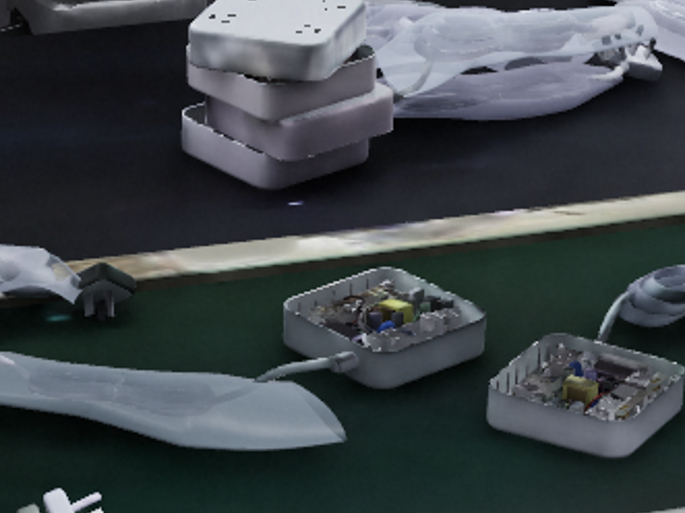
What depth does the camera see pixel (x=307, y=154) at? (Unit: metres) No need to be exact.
3.8m
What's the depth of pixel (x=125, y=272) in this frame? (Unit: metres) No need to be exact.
3.7m
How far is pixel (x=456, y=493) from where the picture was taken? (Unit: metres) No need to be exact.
3.4m
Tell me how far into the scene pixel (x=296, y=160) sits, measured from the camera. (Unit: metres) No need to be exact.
3.8m
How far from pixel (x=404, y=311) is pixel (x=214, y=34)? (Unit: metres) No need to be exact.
0.3m
